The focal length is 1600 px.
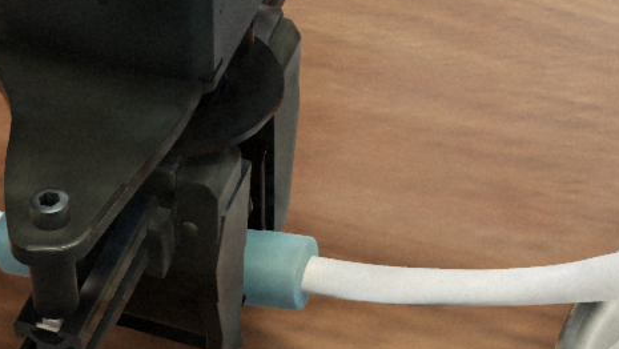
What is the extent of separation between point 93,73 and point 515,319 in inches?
4.26

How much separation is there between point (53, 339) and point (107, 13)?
4.6cm

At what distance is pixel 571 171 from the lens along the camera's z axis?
1.075 feet

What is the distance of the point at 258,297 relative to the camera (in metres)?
0.268

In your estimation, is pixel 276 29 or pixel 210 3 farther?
pixel 276 29

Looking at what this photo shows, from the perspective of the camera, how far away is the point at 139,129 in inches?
8.67

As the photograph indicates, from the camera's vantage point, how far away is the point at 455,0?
362 millimetres

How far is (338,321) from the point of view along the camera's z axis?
0.297 meters

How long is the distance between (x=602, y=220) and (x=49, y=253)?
147 millimetres

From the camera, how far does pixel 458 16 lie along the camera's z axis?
1.176 feet

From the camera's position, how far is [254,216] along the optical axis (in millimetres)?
271

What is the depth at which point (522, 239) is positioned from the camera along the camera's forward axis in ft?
1.030

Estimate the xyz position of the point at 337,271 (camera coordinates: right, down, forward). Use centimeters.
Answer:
(0.5, 1.6, 26.8)

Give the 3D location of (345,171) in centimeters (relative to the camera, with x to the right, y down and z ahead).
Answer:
(0.7, -0.1, 32.3)

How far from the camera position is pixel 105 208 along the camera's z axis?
209 millimetres

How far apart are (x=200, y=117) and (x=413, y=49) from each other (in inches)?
4.81

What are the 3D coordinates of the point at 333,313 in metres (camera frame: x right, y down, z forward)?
(0.004, 0.026, 0.298)

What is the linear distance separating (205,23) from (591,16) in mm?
161

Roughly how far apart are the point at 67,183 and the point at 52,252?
0.040 feet
